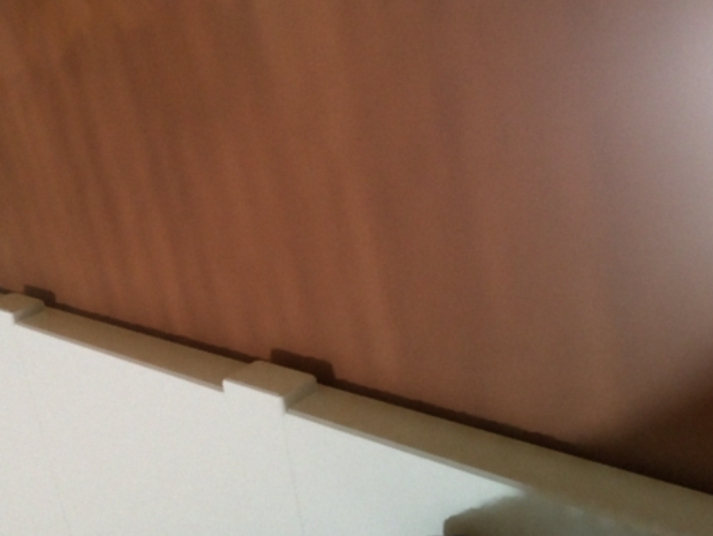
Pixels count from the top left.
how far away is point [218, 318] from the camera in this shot Roughly 0.148 metres.
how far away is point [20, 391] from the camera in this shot Roughly 0.191 metres.
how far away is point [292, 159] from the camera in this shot Roughly 0.122 metres.
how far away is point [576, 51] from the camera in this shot Roughly 0.087 metres.
